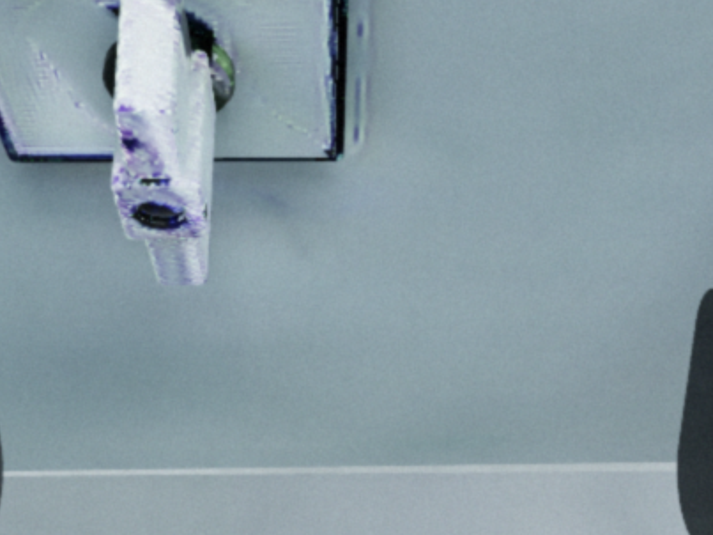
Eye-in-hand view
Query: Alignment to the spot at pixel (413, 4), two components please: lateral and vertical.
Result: You'd go 0.9 cm to the right and 1.6 cm up.
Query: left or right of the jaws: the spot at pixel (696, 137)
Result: It's right for the spot at pixel (696, 137).
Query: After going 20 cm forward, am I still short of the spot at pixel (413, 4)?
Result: No
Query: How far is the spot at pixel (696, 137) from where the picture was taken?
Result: About 18.2 cm from the camera.
